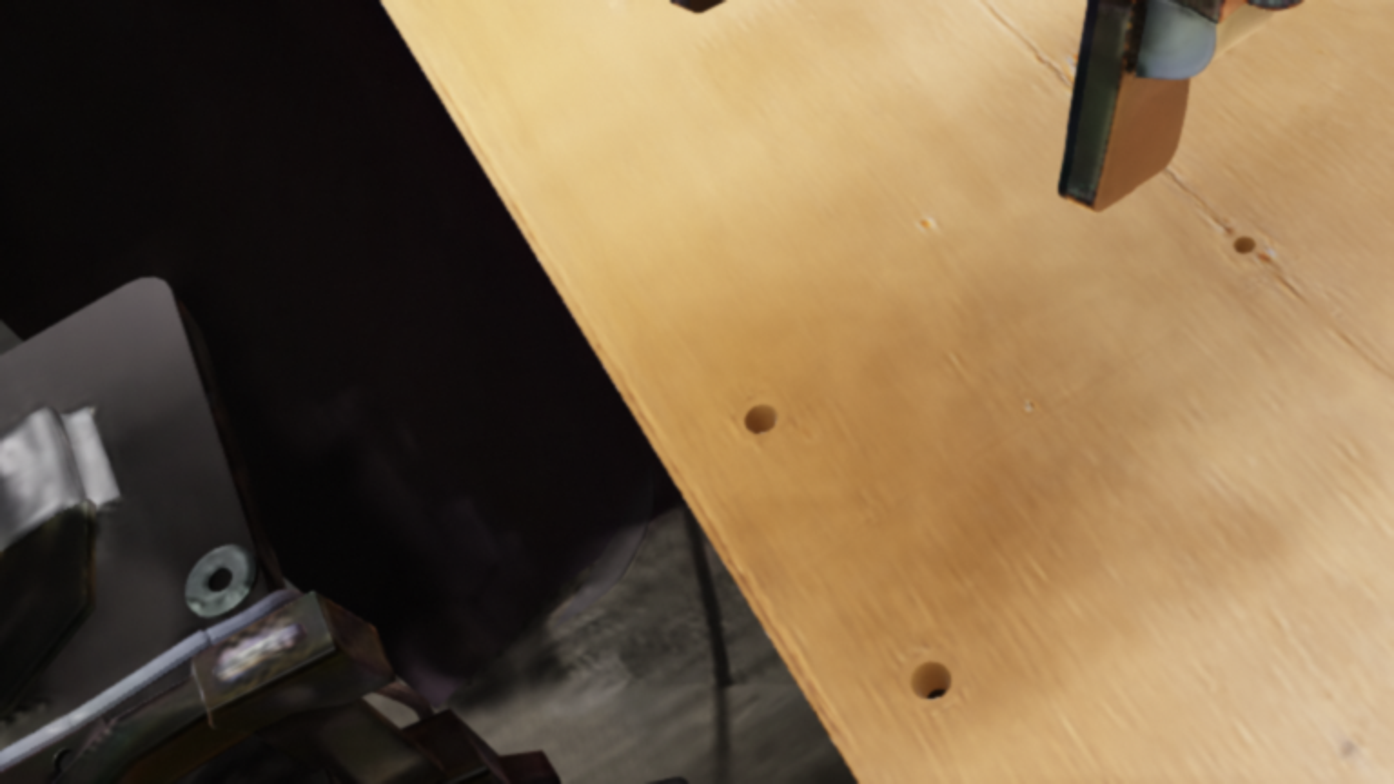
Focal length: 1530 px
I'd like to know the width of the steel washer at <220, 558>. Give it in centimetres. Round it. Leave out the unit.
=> 2
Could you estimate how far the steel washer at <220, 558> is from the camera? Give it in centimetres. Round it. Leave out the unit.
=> 42
